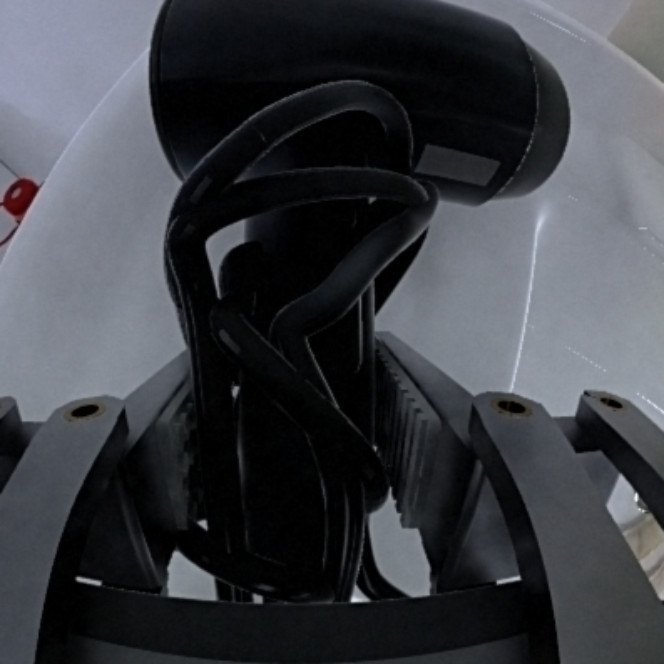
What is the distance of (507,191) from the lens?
0.365 ft

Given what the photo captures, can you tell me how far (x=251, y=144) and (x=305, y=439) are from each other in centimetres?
5.4

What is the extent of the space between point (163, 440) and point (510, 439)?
0.047 m

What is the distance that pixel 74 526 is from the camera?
22 mm

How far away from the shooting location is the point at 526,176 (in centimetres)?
10.2

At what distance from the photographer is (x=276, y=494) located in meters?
0.069

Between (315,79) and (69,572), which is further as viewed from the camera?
(315,79)

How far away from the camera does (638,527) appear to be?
0.814 feet

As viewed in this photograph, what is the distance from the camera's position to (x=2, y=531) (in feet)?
0.060

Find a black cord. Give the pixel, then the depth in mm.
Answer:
[353, 445], 56 mm

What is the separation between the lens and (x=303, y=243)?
0.252 feet

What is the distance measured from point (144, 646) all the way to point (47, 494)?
0.054 feet

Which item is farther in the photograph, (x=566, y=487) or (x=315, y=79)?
(x=315, y=79)

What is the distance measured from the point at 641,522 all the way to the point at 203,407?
41.7cm

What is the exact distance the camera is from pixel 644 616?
1.3cm

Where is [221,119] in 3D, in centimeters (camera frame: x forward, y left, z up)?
(8.2, 2.5, 5.4)

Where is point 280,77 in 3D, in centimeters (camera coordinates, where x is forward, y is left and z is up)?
(7.6, 1.0, 6.1)

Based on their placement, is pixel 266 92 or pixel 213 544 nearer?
pixel 213 544
